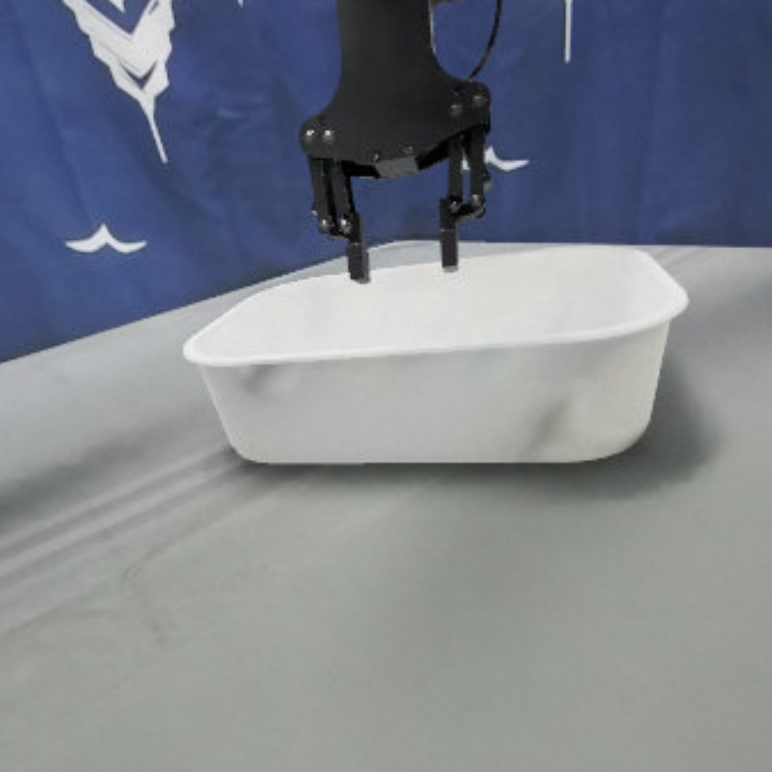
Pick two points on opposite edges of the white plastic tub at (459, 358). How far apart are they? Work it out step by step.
Physical size ≈ 21.2 cm
Opposite edges: (183, 353), (661, 353)
Size in the image = 661 − 183 = 478 px
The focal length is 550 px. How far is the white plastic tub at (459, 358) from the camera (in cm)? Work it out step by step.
Distance = focal length × physical size / size in the image = 550 × 21.2 / 478 = 24.4 cm
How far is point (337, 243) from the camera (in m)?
0.79
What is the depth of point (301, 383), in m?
0.26
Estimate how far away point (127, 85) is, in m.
0.60
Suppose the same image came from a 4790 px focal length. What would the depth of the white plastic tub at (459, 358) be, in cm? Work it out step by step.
Distance = focal length × physical size / size in the image = 4790 × 21.2 / 478 = 212.4 cm
